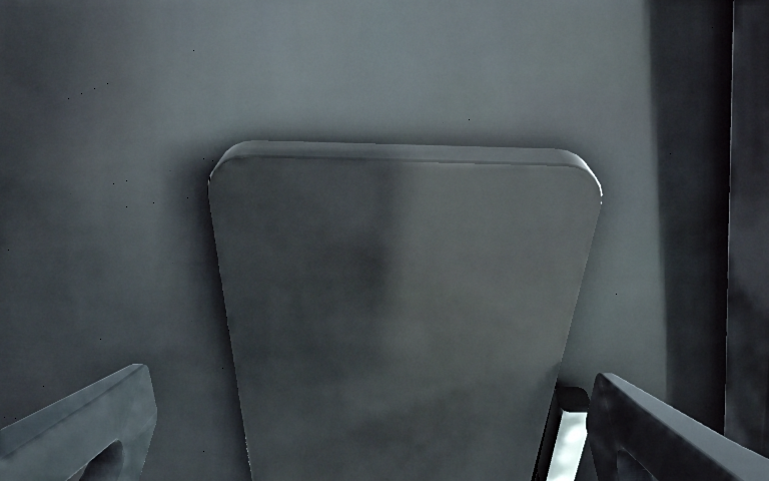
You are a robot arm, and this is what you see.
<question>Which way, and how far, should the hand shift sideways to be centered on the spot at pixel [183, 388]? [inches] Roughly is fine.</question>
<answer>Left 2 inches.</answer>
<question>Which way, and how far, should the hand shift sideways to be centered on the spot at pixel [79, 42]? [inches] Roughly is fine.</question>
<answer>Left 2 inches.</answer>
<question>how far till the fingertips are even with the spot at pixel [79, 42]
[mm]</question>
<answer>19 millimeters.</answer>
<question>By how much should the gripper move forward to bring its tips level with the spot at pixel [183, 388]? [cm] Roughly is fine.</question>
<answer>3 centimeters.</answer>
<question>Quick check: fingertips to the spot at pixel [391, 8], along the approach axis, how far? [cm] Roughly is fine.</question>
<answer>2 centimeters.</answer>
